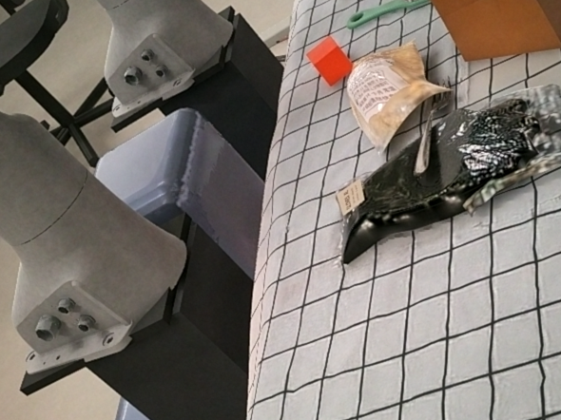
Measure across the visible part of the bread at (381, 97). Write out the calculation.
Physical size ~ 8.6 cm
Edges: (355, 117), (424, 67)
Size in the image = sqrt((424 - 355)**2 + (117 - 67)**2) = 85 px
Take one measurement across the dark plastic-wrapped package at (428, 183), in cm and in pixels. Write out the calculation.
Physical size ~ 22.4 cm
Edges: (341, 236), (560, 105)
Size in the image = sqrt((560 - 341)**2 + (236 - 105)**2) = 255 px
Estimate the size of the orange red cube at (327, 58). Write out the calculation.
Physical size ~ 4.9 cm
Edges: (317, 45), (343, 77)
Size in the image = sqrt((343 - 317)**2 + (77 - 45)**2) = 41 px
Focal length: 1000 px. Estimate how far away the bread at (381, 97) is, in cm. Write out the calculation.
Depth = focal length * physical size / size in the image = 1000 * 8.6 / 85 = 101.2 cm
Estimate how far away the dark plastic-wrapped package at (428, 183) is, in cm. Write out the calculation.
Depth = focal length * physical size / size in the image = 1000 * 22.4 / 255 = 87.8 cm
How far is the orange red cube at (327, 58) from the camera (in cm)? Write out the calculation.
Depth = focal length * physical size / size in the image = 1000 * 4.9 / 41 = 119.5 cm
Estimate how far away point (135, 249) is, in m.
1.039
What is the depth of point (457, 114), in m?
0.927
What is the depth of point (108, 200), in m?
1.035
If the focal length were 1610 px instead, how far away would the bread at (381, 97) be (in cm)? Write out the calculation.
Depth = focal length * physical size / size in the image = 1610 * 8.6 / 85 = 162.9 cm
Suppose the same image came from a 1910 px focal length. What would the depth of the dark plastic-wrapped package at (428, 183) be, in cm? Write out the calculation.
Depth = focal length * physical size / size in the image = 1910 * 22.4 / 255 = 167.8 cm
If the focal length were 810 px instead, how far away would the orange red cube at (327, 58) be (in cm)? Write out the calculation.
Depth = focal length * physical size / size in the image = 810 * 4.9 / 41 = 96.8 cm
